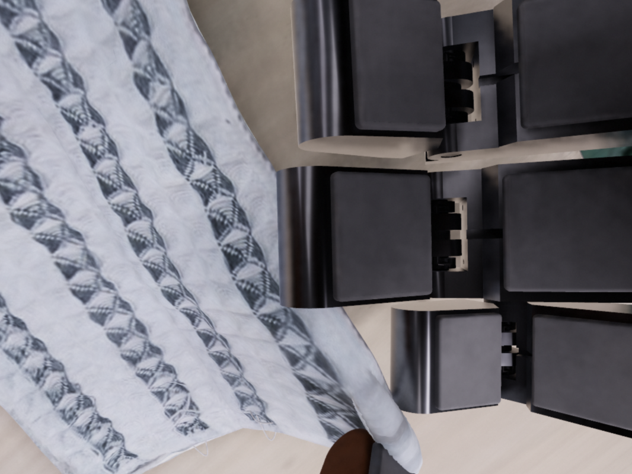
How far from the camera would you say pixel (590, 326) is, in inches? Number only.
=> 4.5
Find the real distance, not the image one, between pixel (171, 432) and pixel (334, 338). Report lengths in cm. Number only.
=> 10.2
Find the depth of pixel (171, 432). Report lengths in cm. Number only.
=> 17.5
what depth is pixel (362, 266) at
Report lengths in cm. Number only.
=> 8.8
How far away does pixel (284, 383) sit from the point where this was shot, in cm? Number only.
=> 14.1
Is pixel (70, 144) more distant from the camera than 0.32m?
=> no
